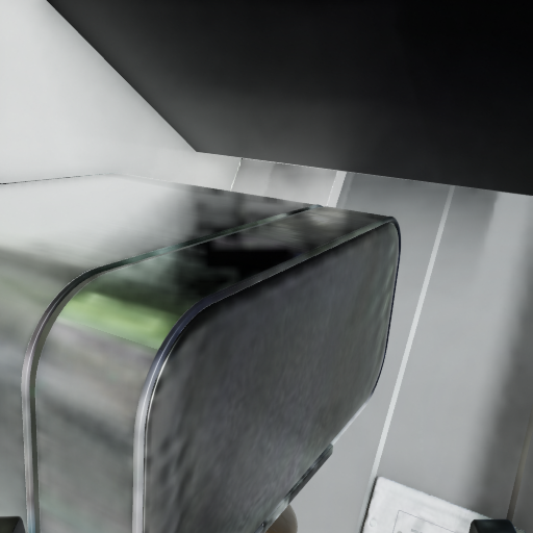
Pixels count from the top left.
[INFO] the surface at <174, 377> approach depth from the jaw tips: 5 cm.
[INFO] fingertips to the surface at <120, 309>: 7 cm.
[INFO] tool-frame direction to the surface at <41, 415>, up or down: Down.
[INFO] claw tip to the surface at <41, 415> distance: 9 cm.
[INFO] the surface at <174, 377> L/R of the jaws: Left.
